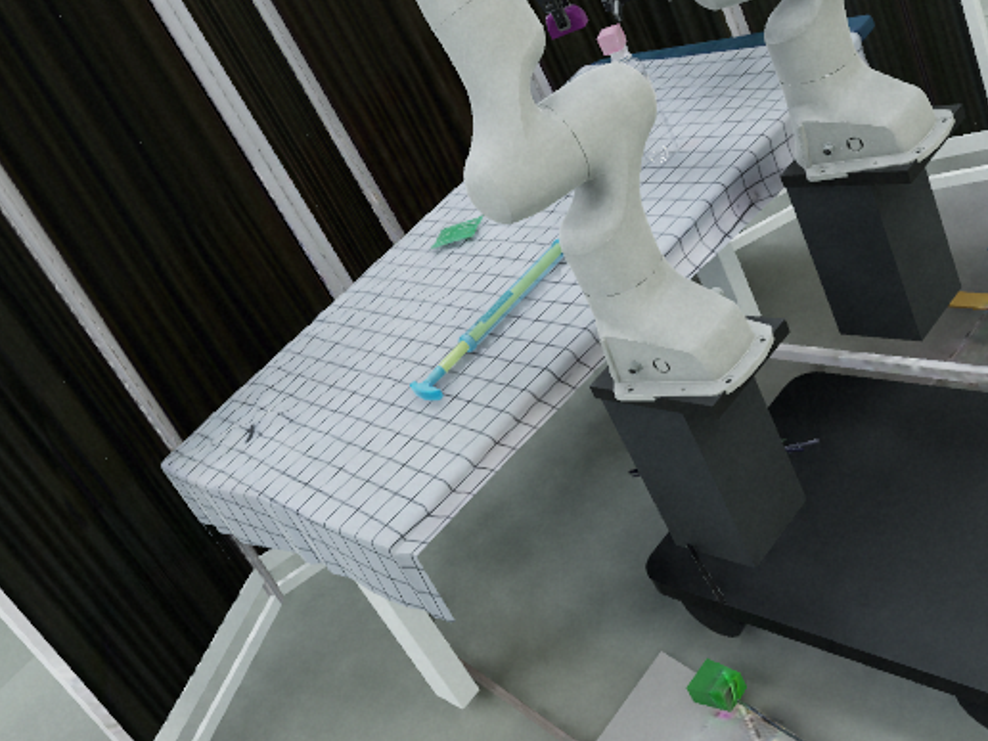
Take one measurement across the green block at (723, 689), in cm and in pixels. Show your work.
Physical size ≈ 7.9 cm
Edge pixels: (693, 676), (740, 697)
Size in the image = √((740 - 693)² + (697 - 676)²) = 51 px
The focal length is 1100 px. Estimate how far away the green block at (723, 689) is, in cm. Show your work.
Depth = focal length · physical size / size in the image = 1100 · 7.9 / 51 = 170.4 cm
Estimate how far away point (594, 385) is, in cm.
148.7
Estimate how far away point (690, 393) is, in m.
1.37
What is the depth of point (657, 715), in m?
1.83
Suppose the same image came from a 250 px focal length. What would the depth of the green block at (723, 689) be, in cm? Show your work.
Depth = focal length · physical size / size in the image = 250 · 7.9 / 51 = 38.7 cm
